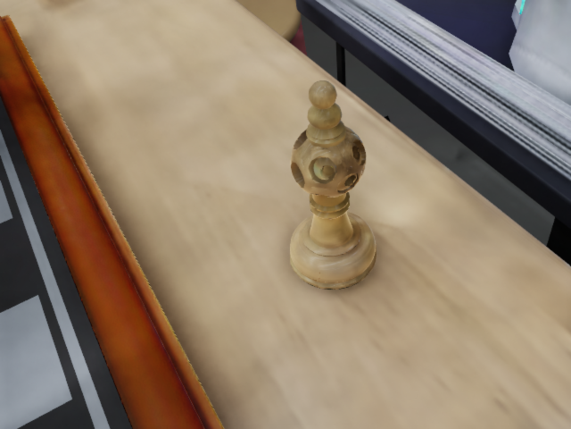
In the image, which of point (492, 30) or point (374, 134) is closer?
point (374, 134)

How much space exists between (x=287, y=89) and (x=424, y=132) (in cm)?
159.5

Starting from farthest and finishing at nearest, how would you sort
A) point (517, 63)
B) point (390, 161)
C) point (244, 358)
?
point (517, 63) → point (390, 161) → point (244, 358)

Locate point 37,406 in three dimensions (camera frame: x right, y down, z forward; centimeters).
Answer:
(-6.2, 4.8, 14.8)

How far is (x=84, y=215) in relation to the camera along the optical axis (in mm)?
200

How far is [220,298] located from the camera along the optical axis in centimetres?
19.0

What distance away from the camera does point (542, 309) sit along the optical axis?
0.173 meters

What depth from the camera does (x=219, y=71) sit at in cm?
28.9

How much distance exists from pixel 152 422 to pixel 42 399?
3.0cm

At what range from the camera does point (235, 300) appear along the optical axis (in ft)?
0.620

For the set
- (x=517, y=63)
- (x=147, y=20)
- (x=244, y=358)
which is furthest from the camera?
(x=517, y=63)

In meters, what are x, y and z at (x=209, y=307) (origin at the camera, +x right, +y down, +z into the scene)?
(-0.024, 0.030, 0.188)

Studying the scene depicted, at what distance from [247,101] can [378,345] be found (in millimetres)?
140

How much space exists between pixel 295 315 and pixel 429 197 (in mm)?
68

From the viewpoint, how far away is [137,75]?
0.972 feet

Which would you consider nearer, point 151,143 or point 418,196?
point 418,196

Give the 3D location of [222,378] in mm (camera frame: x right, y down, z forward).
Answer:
(-18, 47, 170)

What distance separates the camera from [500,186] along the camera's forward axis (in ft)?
5.240

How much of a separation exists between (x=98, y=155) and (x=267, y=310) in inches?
4.53

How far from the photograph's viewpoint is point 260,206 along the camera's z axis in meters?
0.219

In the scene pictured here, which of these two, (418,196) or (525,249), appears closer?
(525,249)

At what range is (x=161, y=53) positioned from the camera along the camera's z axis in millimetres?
310

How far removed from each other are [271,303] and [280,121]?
97 mm
